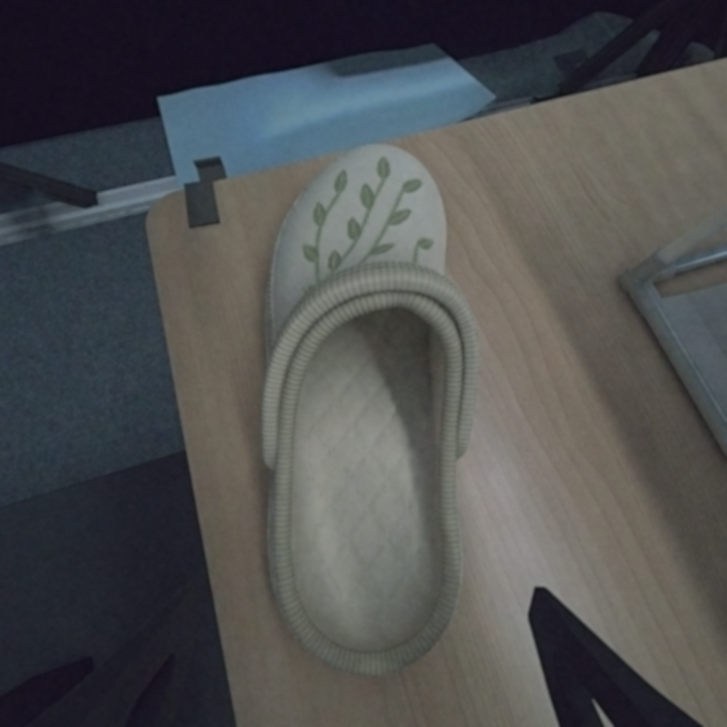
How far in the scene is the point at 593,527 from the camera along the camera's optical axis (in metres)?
0.203

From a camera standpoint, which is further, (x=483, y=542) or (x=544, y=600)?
(x=483, y=542)

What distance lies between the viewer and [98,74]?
0.938 metres

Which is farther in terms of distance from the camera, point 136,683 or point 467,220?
point 467,220

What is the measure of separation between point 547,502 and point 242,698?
187 millimetres

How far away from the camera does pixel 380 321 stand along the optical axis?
211 mm

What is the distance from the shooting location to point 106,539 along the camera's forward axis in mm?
531

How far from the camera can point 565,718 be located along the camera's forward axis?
0.091 m

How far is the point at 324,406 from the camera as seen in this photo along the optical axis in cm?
19.0

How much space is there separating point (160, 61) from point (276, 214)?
3.542 feet

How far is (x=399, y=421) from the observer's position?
18.6 cm

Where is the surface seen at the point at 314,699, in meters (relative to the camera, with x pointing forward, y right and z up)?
(0.179, -0.024, -0.165)

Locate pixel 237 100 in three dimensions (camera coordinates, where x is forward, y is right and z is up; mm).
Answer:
(1034, -357, 746)

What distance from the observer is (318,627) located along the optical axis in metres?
0.148

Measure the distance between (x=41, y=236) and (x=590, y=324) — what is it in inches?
50.27

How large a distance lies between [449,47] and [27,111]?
1214mm

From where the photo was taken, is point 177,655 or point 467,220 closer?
point 177,655

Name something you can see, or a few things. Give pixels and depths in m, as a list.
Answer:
- beige clog (376, 236): 0.177 m
